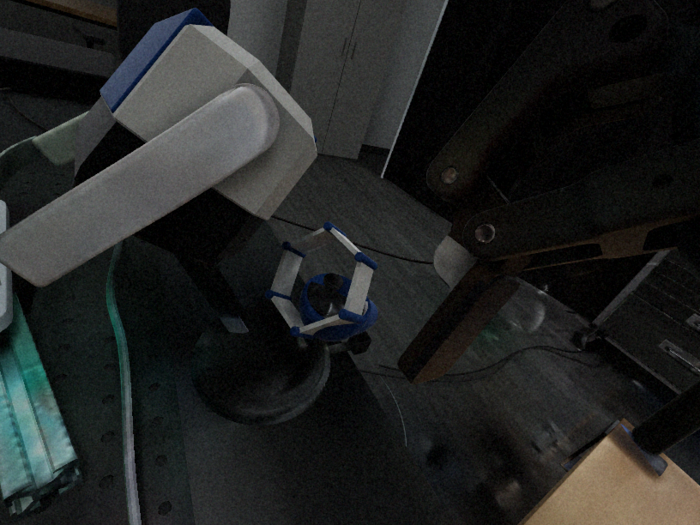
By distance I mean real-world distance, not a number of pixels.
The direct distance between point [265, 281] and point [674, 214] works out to 35.1 cm.
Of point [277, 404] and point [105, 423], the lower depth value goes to point [105, 423].
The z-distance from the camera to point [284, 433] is 24.1 cm.
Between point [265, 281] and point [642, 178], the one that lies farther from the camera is point [265, 281].
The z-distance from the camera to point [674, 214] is 4.9 cm.
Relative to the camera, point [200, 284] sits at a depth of 25.5 cm.
